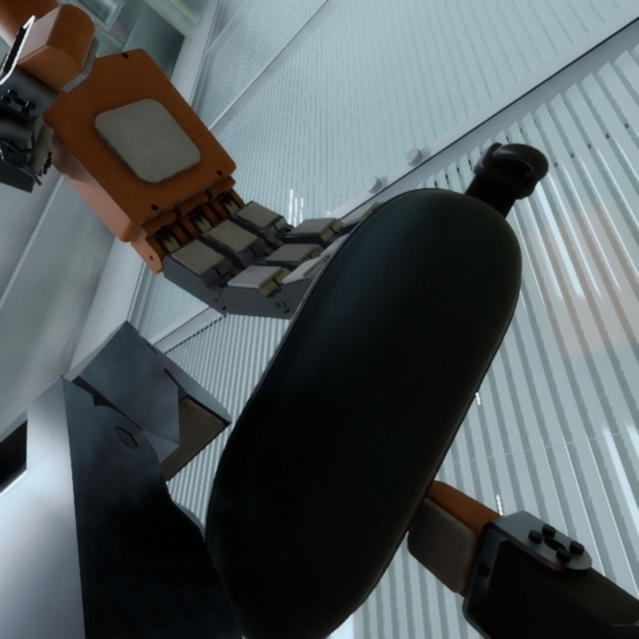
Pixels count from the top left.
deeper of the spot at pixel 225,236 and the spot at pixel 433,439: The spot at pixel 225,236
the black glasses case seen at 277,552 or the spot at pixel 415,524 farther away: The spot at pixel 415,524
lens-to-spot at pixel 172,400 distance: 10.5 cm
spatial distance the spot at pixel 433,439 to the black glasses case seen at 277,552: 5.6 cm
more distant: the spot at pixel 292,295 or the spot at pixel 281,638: The spot at pixel 292,295
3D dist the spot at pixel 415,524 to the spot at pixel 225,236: 26.3 cm
